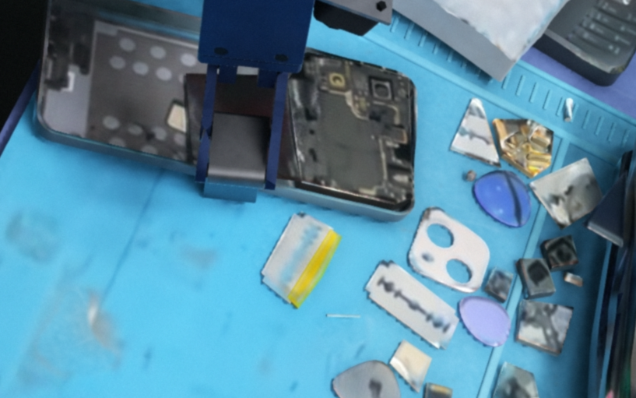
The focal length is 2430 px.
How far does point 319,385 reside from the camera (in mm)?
981

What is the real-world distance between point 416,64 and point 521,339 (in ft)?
0.468

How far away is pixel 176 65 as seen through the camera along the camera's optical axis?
3.401 ft

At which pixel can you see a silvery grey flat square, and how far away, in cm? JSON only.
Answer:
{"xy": [577, 199], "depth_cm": 108.1}

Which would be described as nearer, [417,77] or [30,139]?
[30,139]

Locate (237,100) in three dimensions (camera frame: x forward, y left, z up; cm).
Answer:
(103.2, 3.4, 4.2)

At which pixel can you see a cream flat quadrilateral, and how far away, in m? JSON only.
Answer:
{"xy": [416, 361], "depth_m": 1.002}

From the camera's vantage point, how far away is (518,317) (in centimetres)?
103.7

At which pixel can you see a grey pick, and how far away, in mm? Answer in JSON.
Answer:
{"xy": [367, 392], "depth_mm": 985}

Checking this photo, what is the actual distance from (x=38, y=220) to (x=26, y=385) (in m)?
0.075

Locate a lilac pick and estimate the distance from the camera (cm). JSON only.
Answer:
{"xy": [495, 332], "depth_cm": 102.5}

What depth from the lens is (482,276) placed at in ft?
3.406

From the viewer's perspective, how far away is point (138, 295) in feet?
3.188

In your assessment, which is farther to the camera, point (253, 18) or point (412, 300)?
point (412, 300)

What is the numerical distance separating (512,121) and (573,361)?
0.119 m

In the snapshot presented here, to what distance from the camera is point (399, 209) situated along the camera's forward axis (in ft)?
3.411

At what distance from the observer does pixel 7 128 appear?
3.273 feet

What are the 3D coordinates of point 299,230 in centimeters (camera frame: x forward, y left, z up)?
(101.6, 0.8, -1.3)

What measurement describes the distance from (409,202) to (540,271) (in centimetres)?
6.5

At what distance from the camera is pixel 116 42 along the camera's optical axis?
103.1 cm

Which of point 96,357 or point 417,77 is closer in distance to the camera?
point 96,357
